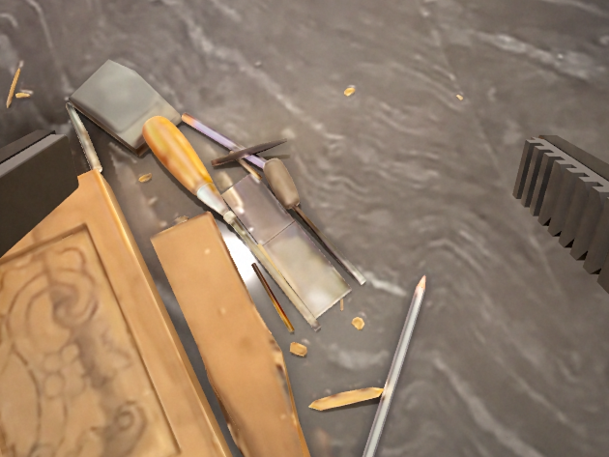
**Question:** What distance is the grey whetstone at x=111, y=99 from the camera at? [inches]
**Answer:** 18.1

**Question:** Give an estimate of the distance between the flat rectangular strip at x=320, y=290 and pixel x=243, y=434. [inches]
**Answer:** 5.0

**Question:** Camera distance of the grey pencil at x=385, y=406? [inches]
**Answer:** 13.8

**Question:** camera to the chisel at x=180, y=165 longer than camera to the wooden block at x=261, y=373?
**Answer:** Yes.

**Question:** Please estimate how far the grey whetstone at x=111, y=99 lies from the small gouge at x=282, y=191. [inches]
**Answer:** 8.0

